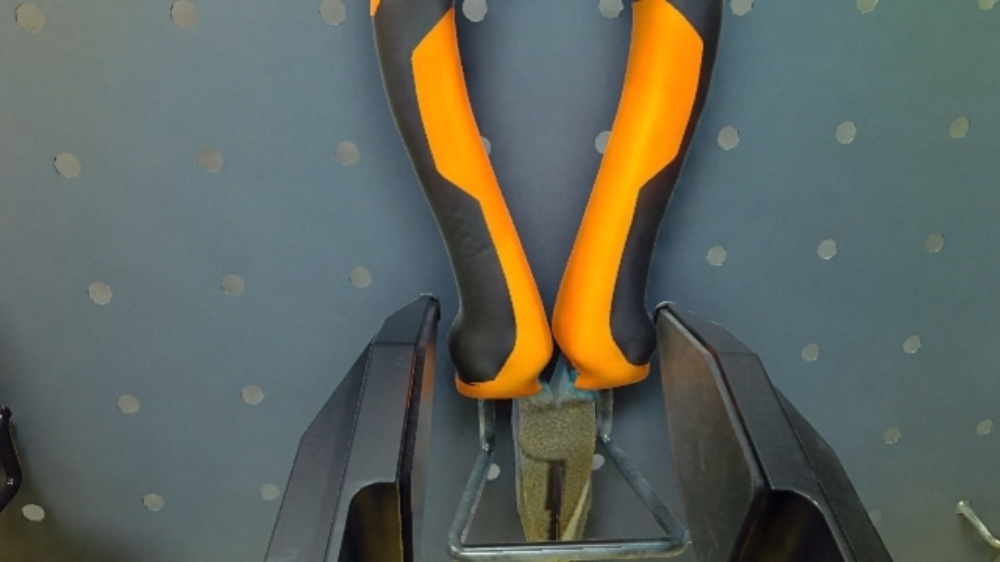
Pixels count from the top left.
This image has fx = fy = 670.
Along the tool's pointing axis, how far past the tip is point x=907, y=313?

2 centimeters.

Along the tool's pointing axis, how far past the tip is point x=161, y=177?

1 centimeter.

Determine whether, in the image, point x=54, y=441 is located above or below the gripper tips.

In the image, point x=54, y=441 is below the gripper tips.

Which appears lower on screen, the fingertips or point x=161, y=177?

The fingertips are lower in the frame.

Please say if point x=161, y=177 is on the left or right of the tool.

Left.

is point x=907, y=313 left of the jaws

No.

